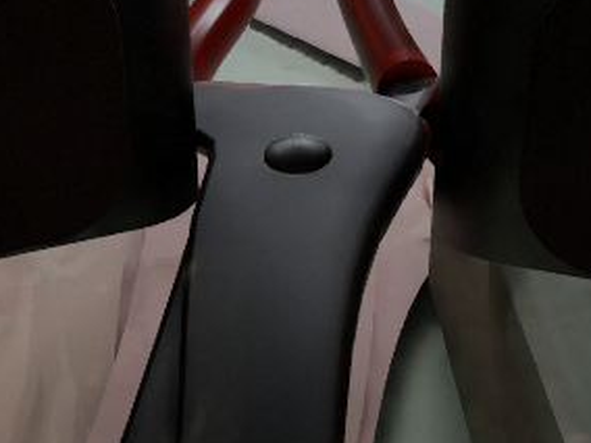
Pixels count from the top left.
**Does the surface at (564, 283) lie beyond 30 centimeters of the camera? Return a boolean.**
false

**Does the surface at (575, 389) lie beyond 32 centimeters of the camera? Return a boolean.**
false

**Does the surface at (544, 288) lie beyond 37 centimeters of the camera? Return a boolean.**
false

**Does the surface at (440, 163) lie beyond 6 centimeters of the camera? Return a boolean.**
true

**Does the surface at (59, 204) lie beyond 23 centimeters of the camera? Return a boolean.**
false

